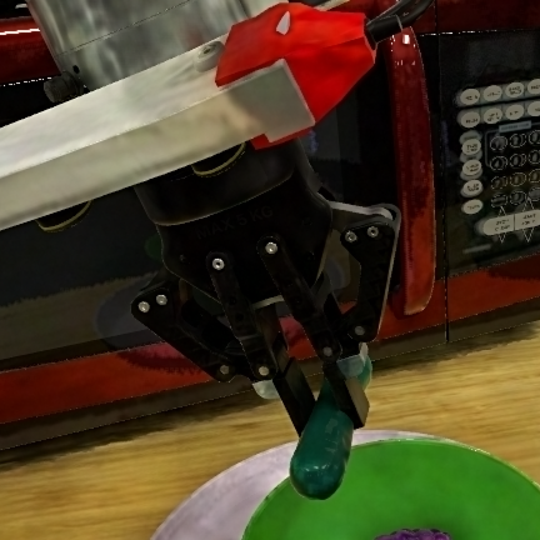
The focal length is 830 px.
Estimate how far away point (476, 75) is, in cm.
57.6
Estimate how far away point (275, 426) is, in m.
0.598
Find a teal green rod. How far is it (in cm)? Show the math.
Position in the image: (331, 428)
Opposite edges: (302, 431), (351, 450)
Apparent size = √((351 - 302)² + (450 - 431)²) = 53 px
True size ≈ 2.4 cm
Depth = focal length · true size / apparent size = 830 · 2.4 / 53 = 37.6 cm
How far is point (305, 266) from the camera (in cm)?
37.1
